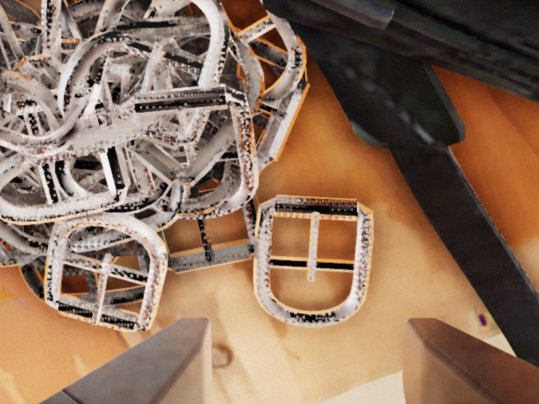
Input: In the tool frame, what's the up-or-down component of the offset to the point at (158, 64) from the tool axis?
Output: Jog 3.9cm up.
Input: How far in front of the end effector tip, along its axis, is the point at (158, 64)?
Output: Something like 1.4cm.
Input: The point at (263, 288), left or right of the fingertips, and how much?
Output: 0.6cm left or so.
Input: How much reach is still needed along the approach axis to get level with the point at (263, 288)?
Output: 2.1cm more.
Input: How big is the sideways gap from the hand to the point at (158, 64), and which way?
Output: Best guess: 2.1cm left.
